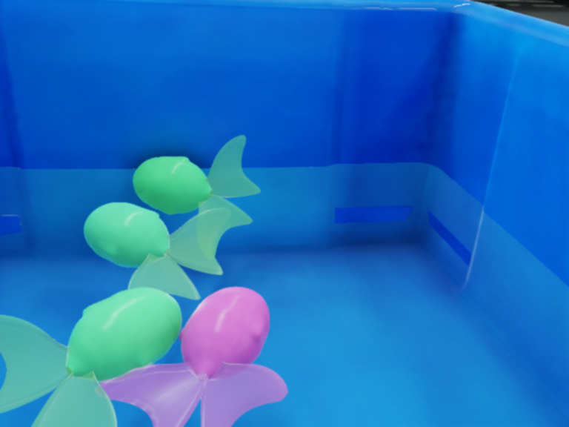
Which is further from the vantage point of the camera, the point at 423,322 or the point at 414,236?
the point at 414,236

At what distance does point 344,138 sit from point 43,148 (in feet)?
0.316

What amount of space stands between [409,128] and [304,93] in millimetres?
41

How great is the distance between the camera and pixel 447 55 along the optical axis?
198mm

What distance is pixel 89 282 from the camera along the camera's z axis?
0.187 m

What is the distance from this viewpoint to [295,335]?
17.0 centimetres

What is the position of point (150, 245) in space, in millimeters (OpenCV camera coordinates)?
(-33, 8, 152)

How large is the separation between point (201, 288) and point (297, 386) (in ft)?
0.165

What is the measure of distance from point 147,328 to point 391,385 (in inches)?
2.69

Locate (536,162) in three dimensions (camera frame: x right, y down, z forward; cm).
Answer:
(6.4, -1.3, 15.4)

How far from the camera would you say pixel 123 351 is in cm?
11.4

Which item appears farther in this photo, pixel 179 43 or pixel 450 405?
pixel 179 43

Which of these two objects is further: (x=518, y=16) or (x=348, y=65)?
(x=348, y=65)

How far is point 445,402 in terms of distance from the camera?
150 millimetres

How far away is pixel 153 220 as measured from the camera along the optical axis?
0.156m

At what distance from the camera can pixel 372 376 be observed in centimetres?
15.7

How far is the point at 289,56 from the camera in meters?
0.188

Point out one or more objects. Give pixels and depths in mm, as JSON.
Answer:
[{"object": "green toy fish", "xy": [152, 254], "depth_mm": 152}]
